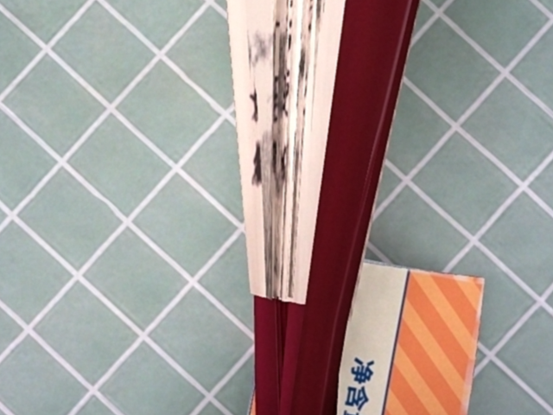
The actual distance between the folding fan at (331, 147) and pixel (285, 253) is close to 3.2cm.
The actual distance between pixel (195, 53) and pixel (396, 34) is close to 19.3cm.
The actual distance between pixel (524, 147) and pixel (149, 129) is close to 19.7cm.
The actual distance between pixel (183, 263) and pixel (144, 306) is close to 3.1cm.
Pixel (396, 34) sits 12.5cm from the camera.
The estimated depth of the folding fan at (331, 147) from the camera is 13.6cm.
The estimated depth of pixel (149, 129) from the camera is 29.9cm.
